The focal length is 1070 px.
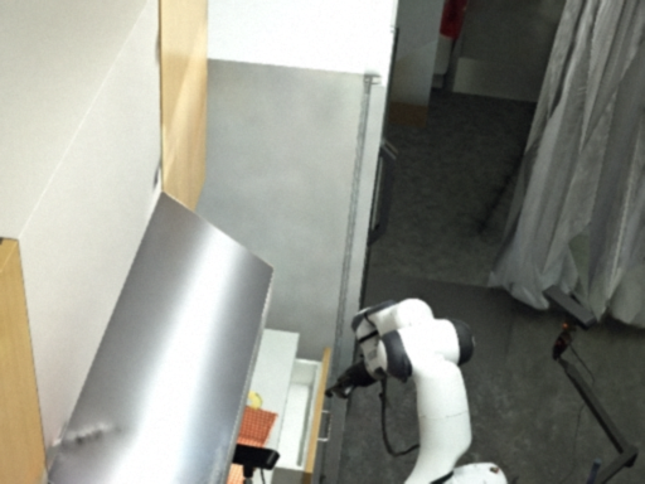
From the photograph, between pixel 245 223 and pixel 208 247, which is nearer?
pixel 208 247

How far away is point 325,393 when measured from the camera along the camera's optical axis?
2986mm

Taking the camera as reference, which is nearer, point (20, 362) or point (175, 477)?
point (20, 362)

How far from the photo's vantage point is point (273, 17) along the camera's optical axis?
109.61 inches

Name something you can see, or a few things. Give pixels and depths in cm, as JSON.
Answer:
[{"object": "light grey panel", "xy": [360, 199], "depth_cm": 282.3}]

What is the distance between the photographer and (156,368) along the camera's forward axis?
1895 millimetres

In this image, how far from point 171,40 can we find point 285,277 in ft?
3.530

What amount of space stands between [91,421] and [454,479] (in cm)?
91.0

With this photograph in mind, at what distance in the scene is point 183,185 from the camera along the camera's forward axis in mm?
2429

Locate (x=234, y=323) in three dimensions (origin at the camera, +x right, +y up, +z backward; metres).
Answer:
(-0.172, -0.159, -2.099)

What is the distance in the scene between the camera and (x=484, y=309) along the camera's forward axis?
176.84 inches

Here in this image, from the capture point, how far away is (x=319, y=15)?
9.198ft

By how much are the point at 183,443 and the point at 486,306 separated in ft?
9.280

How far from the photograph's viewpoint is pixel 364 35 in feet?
8.966

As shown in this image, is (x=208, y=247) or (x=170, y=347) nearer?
(x=170, y=347)

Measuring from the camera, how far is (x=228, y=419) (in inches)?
76.31

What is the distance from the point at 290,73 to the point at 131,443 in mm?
1147

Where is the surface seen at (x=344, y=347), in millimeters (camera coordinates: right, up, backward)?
(65, -312, -3168)
